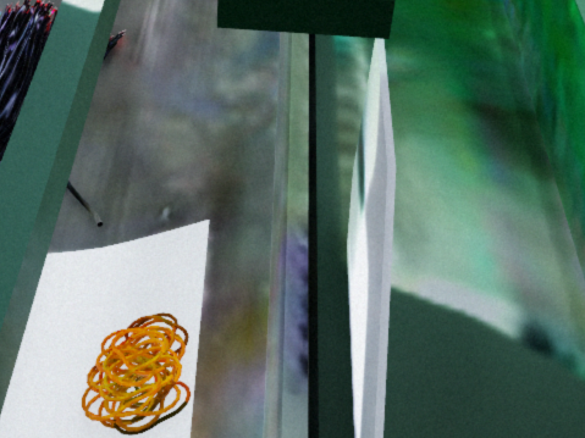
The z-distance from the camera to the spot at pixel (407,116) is 22.6 inches.
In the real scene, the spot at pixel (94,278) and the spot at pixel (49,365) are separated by 2.4 inches, point to point.
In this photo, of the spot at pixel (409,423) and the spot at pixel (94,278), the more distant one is the spot at pixel (94,278).
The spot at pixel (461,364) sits 17.1 inches from the camera.
